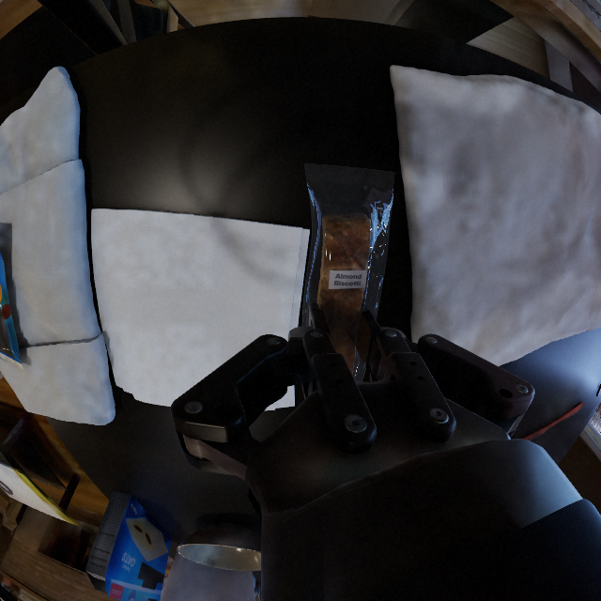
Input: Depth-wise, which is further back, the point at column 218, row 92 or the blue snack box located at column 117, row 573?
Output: the blue snack box located at column 117, row 573
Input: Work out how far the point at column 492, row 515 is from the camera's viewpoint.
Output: about 2.5 cm
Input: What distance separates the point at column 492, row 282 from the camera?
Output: about 19.9 cm
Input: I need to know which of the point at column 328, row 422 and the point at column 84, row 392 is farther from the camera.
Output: the point at column 84, row 392
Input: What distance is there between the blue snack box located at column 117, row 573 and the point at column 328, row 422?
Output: about 46.0 cm
